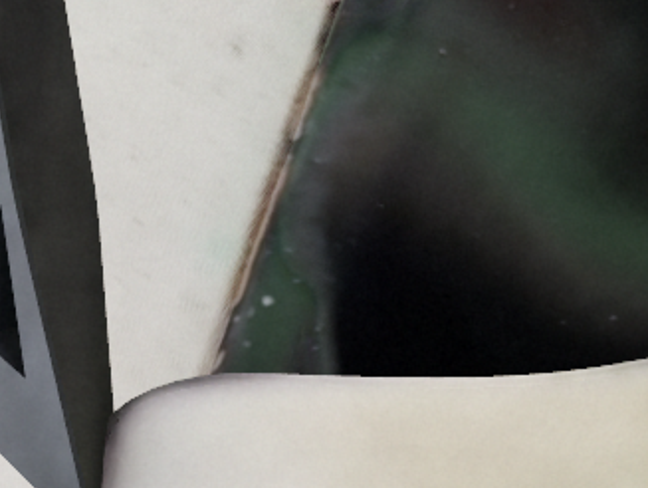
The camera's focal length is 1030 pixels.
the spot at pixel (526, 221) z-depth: 513 mm
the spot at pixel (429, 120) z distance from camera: 522 mm
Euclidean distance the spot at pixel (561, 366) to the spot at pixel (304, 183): 145 mm
